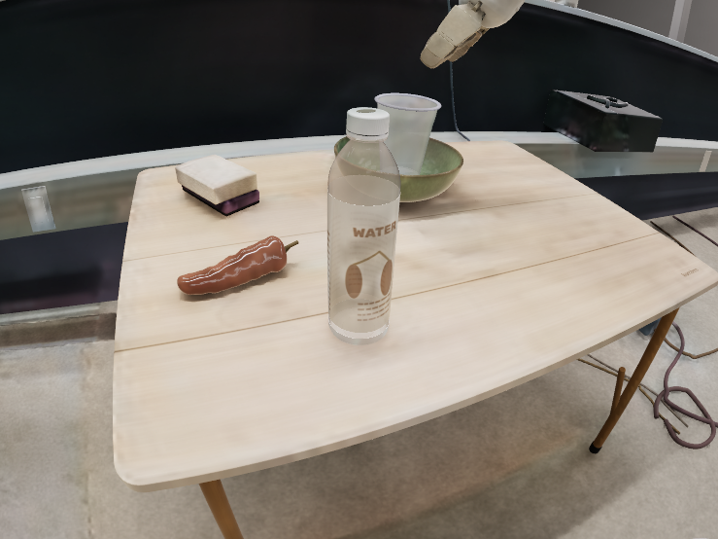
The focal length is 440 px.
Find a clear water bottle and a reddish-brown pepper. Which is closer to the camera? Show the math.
Clear water bottle: pixel (364, 310), depth ≈ 37.3 cm
Reddish-brown pepper: pixel (208, 279), depth ≈ 41.8 cm
Depths: 37.3 < 41.8
Answer: clear water bottle
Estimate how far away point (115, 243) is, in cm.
93.1
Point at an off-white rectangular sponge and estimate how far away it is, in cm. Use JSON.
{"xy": [223, 173], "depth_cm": 57.8}
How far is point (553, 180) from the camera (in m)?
0.83
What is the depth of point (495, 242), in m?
0.59
